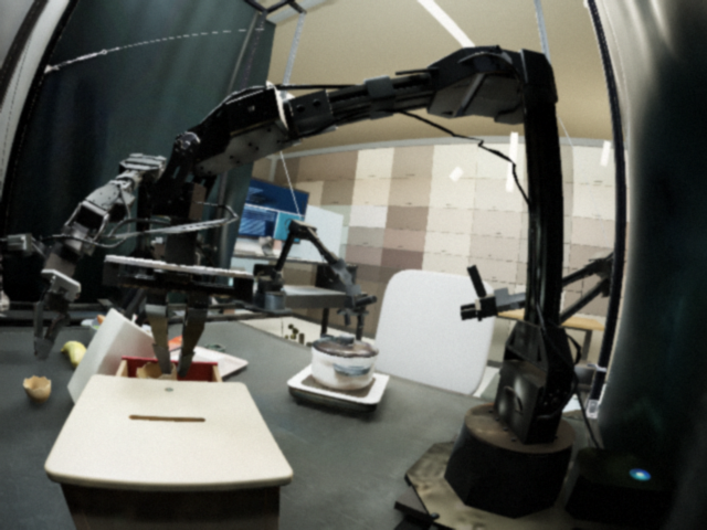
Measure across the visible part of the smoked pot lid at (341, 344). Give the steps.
Physical size: about 11.5 cm
Edges: (312, 341), (377, 349)
Size in pixels = sqrt((377 - 312)^2 + (349 - 341)^2) = 65 px
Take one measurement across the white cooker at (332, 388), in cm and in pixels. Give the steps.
Physical size: about 15.5 cm
Edges: (287, 382), (382, 395)
Size in pixels = sqrt((382 - 287)^2 + (395 - 382)^2) = 96 px
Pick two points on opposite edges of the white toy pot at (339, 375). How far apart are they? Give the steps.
Physical size: about 10.2 cm
Edges: (311, 366), (373, 373)
Size in pixels = sqrt((373 - 311)^2 + (373 - 366)^2) = 62 px
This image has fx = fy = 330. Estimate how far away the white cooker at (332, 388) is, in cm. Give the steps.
Depth = focal length * physical size / size in pixels = 330 * 15.5 / 96 = 53.3 cm
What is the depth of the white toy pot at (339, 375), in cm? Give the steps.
Depth = focal length * physical size / size in pixels = 330 * 10.2 / 62 = 54.3 cm
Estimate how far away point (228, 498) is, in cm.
15.6
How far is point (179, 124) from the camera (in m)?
0.978
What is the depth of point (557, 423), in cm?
24.2
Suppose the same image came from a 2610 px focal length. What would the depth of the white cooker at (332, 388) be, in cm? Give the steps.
Depth = focal length * physical size / size in pixels = 2610 * 15.5 / 96 = 421.4 cm
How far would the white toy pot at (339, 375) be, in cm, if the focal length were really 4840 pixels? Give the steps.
Depth = focal length * physical size / size in pixels = 4840 * 10.2 / 62 = 796.3 cm
